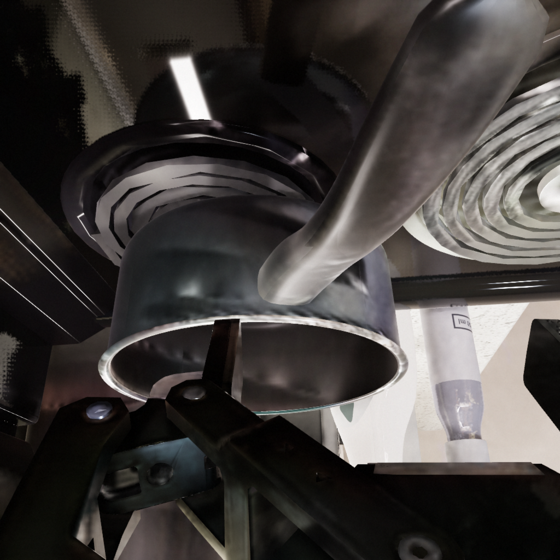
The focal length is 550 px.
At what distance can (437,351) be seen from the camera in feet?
1.59

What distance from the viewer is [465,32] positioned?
0.11 m

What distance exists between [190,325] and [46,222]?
155 mm

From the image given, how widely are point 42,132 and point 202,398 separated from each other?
0.24m

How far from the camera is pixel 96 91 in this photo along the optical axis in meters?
0.27

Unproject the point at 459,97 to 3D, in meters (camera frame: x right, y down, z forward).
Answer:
(0.039, -0.040, 0.121)

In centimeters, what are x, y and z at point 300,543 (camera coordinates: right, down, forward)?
(0.3, 3.9, 8.3)

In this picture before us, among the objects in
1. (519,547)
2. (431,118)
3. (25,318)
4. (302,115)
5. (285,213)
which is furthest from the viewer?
(25,318)

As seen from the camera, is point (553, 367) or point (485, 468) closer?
point (485, 468)

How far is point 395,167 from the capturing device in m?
0.14

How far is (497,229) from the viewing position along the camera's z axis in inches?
14.29

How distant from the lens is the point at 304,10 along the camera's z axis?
231 millimetres

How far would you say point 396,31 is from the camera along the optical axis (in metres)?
0.24

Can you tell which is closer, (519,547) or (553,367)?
(519,547)

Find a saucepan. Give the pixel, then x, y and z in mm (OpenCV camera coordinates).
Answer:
(190, 275), at (-48, -2, 292)

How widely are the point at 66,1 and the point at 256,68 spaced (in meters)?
0.08

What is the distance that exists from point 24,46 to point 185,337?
0.822ft

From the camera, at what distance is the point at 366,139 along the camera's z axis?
0.14 metres

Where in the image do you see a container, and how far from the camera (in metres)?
[453,396], 0.462 metres
